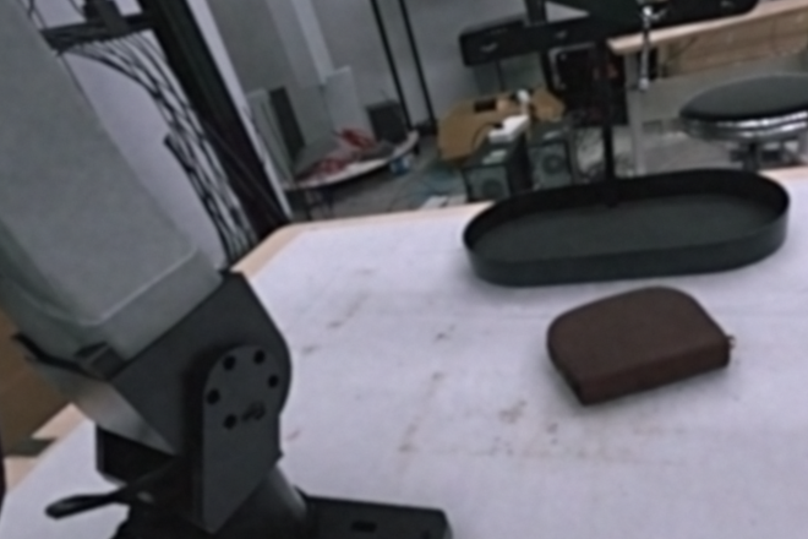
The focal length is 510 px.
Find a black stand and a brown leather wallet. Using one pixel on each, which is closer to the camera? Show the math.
Black stand: at (704, 228), depth ≈ 47.6 cm
Brown leather wallet: at (638, 324), depth ≈ 34.8 cm
Compare the depths: 34.8 < 47.6
Answer: brown leather wallet
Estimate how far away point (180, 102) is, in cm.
130.4
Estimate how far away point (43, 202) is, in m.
0.160
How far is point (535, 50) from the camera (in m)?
0.470
